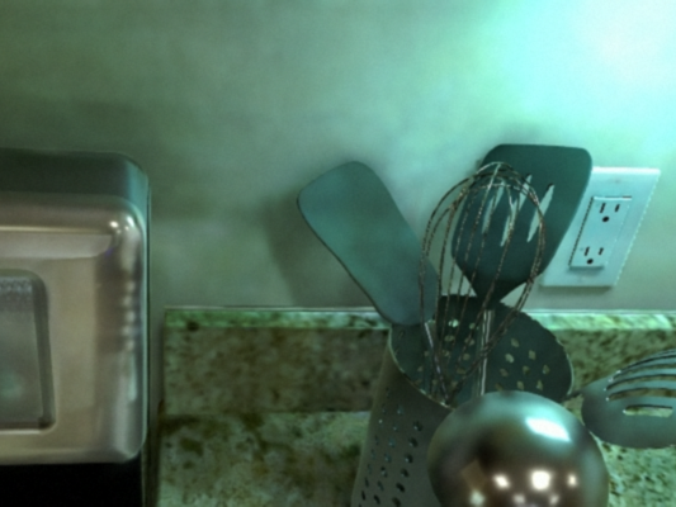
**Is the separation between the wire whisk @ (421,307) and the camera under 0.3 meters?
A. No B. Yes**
A

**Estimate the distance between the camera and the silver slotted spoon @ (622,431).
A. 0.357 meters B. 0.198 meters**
A

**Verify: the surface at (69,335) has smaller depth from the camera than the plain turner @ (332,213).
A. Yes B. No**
A

